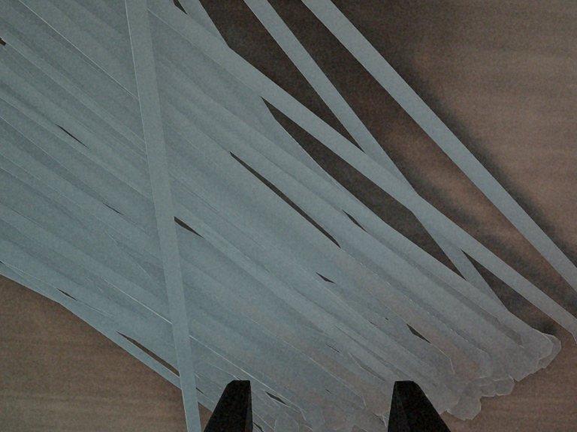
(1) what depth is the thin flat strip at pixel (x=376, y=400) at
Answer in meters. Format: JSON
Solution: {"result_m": 0.128}
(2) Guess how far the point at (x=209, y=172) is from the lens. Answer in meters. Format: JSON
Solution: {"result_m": 0.104}
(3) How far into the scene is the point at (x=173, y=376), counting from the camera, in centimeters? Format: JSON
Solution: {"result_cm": 13.2}
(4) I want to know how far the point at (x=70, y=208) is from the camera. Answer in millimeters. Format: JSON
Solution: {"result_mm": 105}
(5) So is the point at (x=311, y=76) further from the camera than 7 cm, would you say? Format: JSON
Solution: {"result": true}
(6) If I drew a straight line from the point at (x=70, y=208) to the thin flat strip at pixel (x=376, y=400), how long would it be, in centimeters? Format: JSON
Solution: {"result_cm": 6.6}
